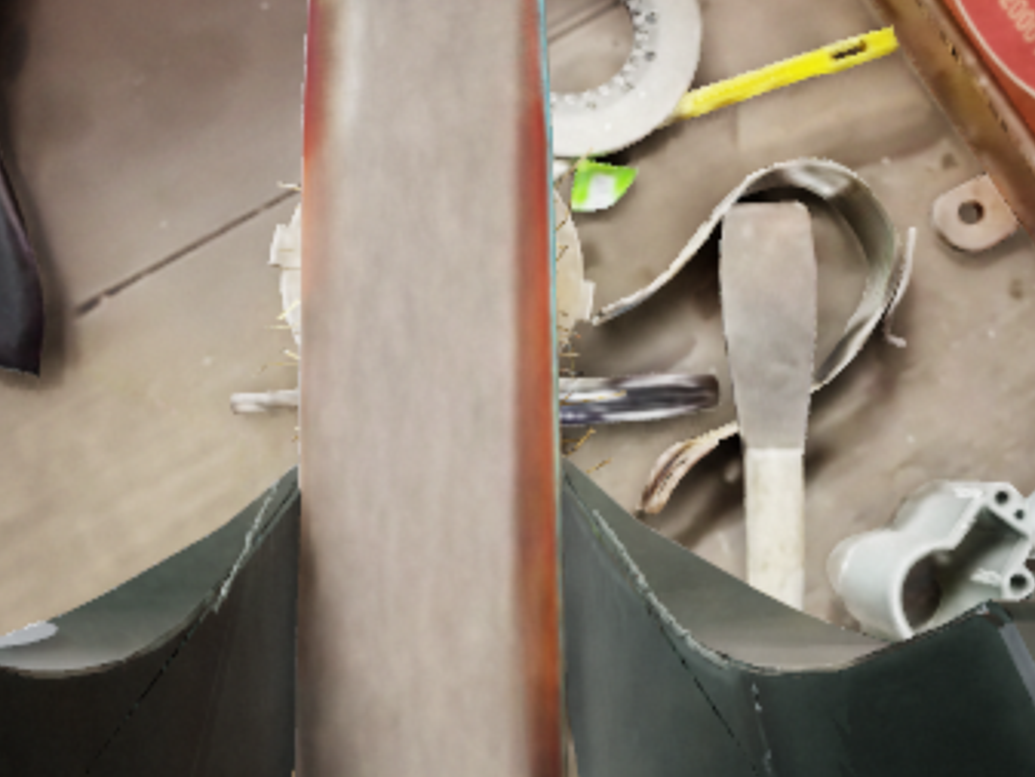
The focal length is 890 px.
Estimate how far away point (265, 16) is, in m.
0.37
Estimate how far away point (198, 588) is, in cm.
9.0
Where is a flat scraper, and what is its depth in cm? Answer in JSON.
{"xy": [775, 495], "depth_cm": 32.8}
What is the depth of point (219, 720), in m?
0.09
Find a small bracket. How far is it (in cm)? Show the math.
Location: (944, 222)
Opposite edges: (940, 239), (1004, 197)
Apparent size = √((1004 - 940)² + (239 - 197)²) = 77 px
True size ≈ 3.1 cm
Depth = focal length × true size / apparent size = 890 × 3.1 / 77 = 35.8 cm
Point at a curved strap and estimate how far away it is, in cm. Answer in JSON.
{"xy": [839, 191], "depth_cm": 34.7}
